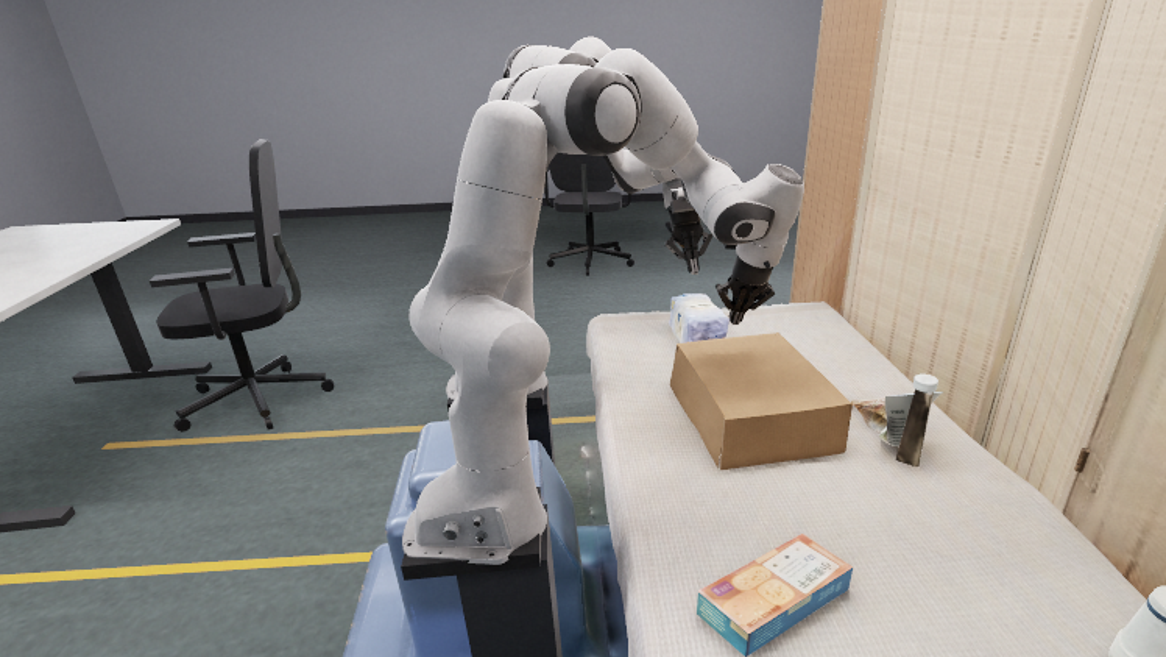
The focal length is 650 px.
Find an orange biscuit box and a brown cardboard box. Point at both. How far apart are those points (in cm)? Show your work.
Orange biscuit box: at (808, 585), depth ≈ 89.7 cm
Brown cardboard box: at (763, 412), depth ≈ 119.6 cm
Gap in the image plane ≈ 22.8 cm
Depth gap = 119.6 - 89.7 = 29.9 cm
Distance = √(gap in the image plane² + depth gap²) = √(22.8² + 29.9²) = 37.6 cm
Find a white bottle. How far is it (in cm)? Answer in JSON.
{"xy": [1157, 648], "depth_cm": 77.7}
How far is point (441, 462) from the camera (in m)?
1.20
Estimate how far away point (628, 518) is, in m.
1.09
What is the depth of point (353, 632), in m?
1.45
